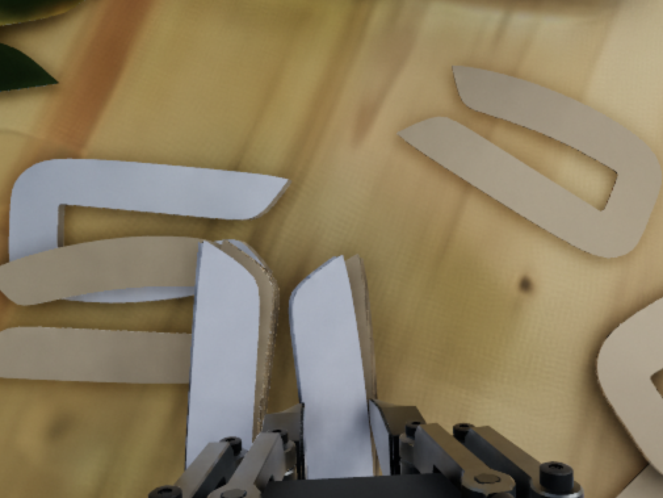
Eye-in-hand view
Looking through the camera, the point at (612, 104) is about 11.3 inches away.
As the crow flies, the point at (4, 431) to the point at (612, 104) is 12.7 inches.
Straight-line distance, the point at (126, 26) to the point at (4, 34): 2.3 inches.
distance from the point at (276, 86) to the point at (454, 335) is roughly 5.8 inches
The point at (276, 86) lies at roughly 11.1 inches from the camera.
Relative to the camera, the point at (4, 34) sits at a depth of 11.0 inches.
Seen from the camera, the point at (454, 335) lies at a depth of 10.6 inches.
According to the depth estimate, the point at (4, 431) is 10.1 inches from the camera.
